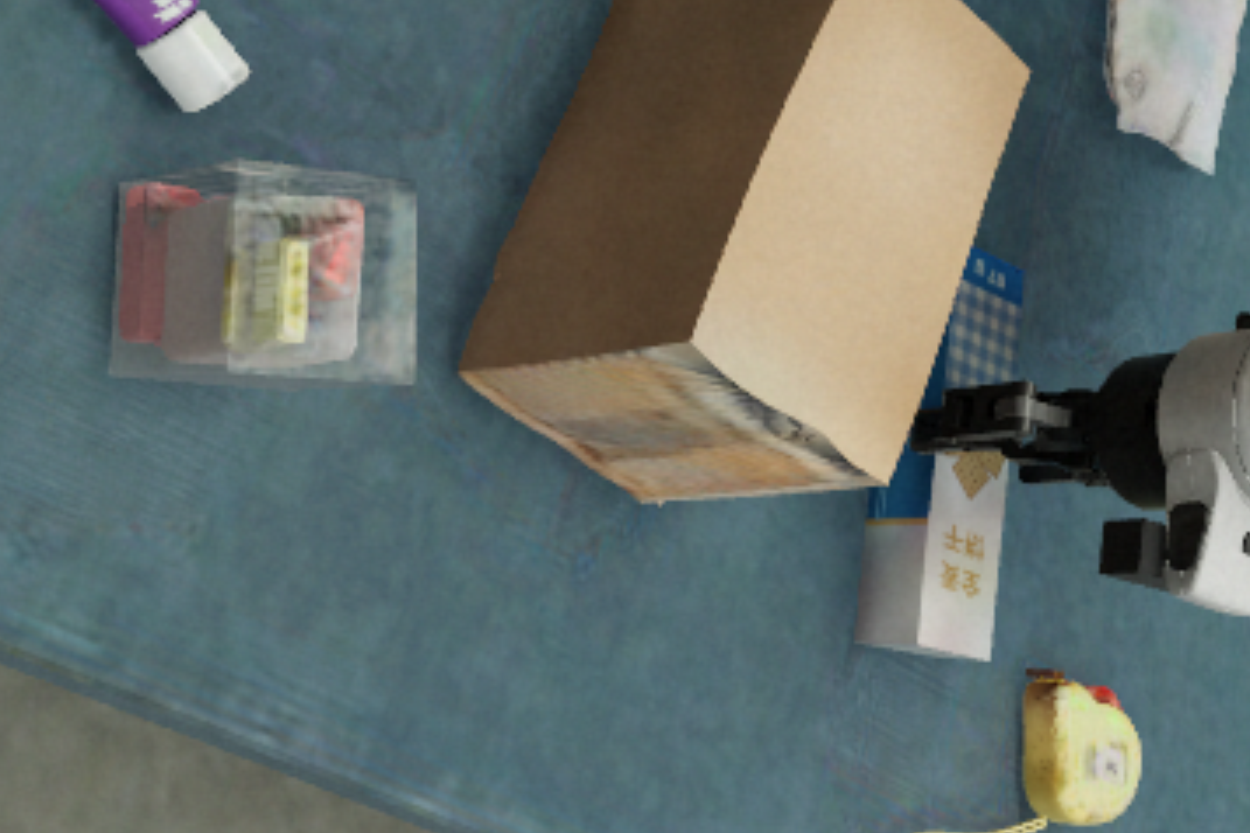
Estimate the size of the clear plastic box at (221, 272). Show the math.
Actual size: about 12.7 cm
Edges: (115, 266), (416, 283)
Size in pixels = sqrt((416 - 115)^2 + (283 - 266)^2) = 301 px
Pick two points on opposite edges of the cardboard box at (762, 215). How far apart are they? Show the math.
Actual size: about 20.5 cm
Edges: (553, 137), (955, 288)
Size in pixels = sqrt((955 - 553)^2 + (288 - 137)^2) = 429 px
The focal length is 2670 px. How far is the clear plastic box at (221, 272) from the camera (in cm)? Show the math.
Depth = focal length * actual size / size in pixels = 2670 * 12.7 / 301 = 112.7 cm
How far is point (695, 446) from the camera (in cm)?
120.5
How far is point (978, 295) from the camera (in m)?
1.393
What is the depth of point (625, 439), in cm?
122.0
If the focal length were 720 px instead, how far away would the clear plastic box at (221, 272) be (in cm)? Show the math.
Depth = focal length * actual size / size in pixels = 720 * 12.7 / 301 = 30.4 cm
